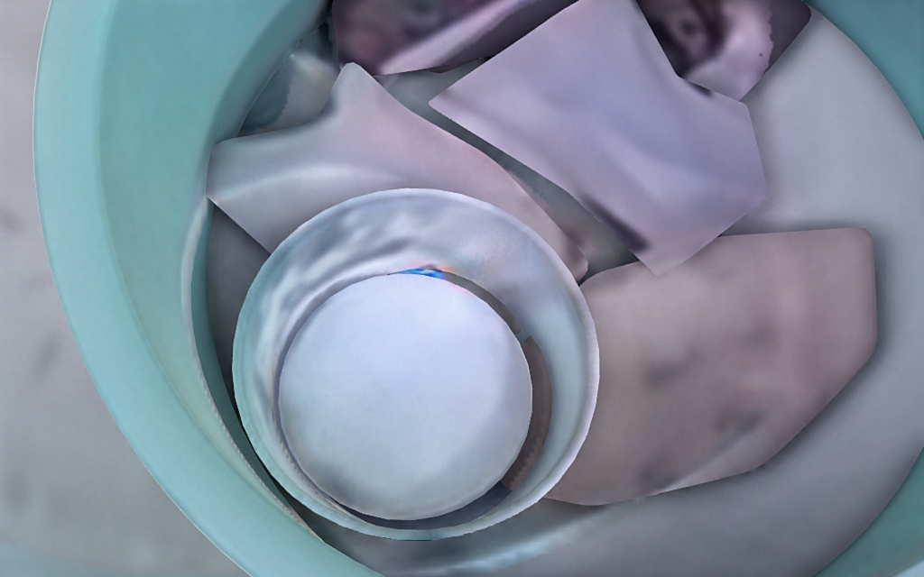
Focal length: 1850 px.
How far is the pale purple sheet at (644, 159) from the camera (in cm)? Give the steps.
True size ≈ 9.6 cm
Opposite edges: (518, 39), (721, 232)
Apparent size = √((721 - 518)² + (232 - 39)²) = 280 px
Depth = focal length × true size / apparent size = 1850 × 9.6 / 280 = 63.4 cm
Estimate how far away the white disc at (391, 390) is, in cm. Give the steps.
True size ≈ 8.2 cm
Opposite edges: (290, 345), (520, 449)
Apparent size = √((520 - 290)² + (449 - 345)²) = 252 px
Depth = focal length × true size / apparent size = 1850 × 8.2 / 252 = 60.2 cm
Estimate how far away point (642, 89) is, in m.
0.634
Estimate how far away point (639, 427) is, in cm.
61.6
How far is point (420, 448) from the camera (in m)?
0.583
